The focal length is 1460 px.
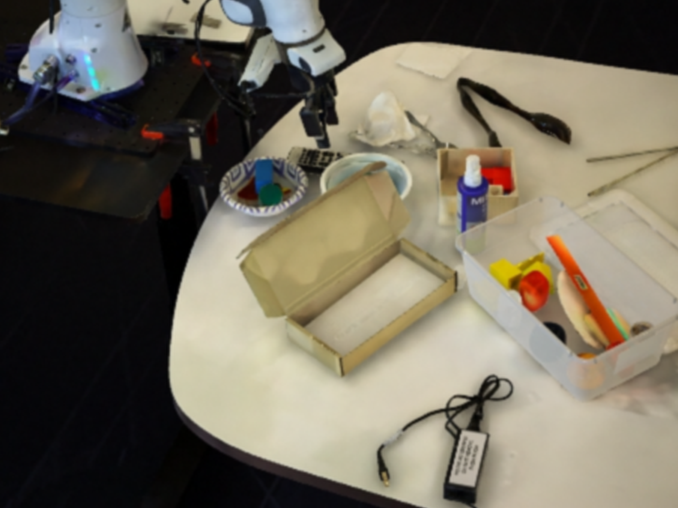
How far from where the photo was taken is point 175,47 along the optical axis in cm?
257.6

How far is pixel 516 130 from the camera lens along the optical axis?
266.1 cm

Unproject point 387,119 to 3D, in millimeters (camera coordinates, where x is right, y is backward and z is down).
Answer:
(87, -2636, -242)

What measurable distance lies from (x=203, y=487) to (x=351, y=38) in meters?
1.66

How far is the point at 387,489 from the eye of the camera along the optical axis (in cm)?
206.6

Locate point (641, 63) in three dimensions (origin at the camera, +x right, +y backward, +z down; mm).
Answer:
(840, -4076, -529)

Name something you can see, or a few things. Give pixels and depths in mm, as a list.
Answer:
- blue patterned bowl (292, 178): 2550 mm
- open cardboard box (326, 227): 2319 mm
- napkin (388, 117): 2639 mm
- black power adapter (469, 480): 2035 mm
- beige elongated toy (564, 284): 2289 mm

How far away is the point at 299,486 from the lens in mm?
3024

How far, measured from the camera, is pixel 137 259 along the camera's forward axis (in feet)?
11.68

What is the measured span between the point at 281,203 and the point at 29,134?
1.445 ft

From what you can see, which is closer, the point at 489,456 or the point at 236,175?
the point at 489,456

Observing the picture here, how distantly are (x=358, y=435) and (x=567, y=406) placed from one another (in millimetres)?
313

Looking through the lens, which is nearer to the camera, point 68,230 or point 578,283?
point 578,283

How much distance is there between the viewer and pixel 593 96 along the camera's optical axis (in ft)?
8.94

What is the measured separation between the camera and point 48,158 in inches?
95.33

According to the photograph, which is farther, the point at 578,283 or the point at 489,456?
the point at 578,283

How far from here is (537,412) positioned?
216.0 centimetres

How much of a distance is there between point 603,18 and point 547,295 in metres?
2.13
